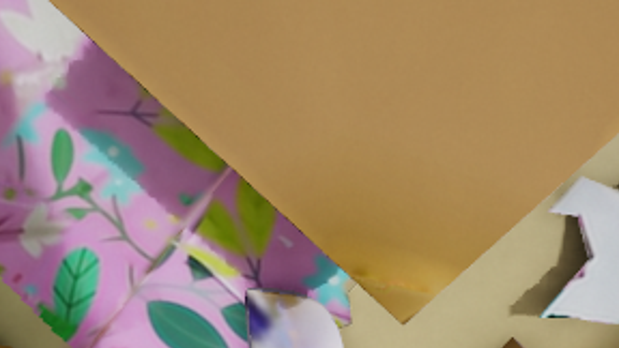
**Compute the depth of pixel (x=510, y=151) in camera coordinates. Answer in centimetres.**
~12.9 centimetres

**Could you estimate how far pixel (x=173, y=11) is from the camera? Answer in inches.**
~4.8 inches

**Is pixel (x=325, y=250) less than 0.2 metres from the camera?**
yes

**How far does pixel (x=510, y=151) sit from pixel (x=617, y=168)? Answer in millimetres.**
~101 millimetres

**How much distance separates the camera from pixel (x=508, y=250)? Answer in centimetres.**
~20.9 centimetres

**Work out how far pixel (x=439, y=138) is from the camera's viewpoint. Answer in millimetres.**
~128 millimetres

